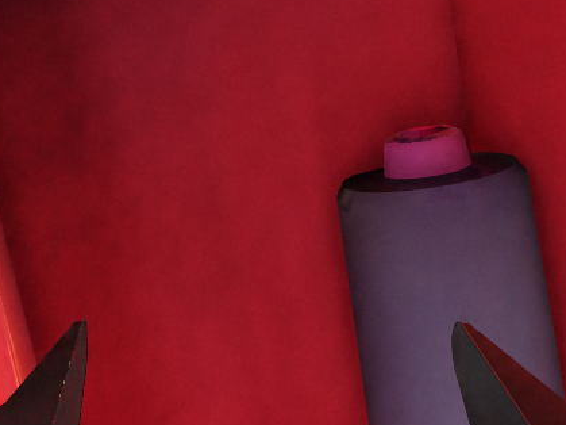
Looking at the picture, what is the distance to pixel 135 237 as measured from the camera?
13.43 inches

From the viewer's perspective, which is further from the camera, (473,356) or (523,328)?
(523,328)

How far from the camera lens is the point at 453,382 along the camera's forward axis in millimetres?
328

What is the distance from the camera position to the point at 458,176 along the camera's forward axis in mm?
327

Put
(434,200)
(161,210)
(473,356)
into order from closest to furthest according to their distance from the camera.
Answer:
(473,356), (434,200), (161,210)

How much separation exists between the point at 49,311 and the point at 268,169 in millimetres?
88

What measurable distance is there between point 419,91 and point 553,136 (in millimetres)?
54

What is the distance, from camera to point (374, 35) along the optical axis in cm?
35.9

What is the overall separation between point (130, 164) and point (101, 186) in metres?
0.01

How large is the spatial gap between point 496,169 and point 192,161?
99 mm

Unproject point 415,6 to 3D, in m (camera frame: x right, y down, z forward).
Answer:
(0.047, -0.073, 0.362)

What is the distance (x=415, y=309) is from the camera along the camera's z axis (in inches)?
12.85

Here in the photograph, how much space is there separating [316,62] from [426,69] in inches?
1.63

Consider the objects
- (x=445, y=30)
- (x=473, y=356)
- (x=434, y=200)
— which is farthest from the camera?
(x=445, y=30)

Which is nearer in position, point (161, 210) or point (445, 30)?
point (161, 210)

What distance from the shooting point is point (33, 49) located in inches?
12.66

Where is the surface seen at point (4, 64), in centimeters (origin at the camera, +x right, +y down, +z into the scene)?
(-8.9, -4.7, 31.9)

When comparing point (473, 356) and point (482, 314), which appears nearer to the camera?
point (473, 356)

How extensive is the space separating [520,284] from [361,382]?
7.6 cm

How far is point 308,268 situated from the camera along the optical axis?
0.36 meters

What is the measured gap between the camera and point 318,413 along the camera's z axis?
37.2cm

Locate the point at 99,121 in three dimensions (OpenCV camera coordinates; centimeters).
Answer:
(-6.0, -3.0, 33.2)

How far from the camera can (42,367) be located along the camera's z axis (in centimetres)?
13.2
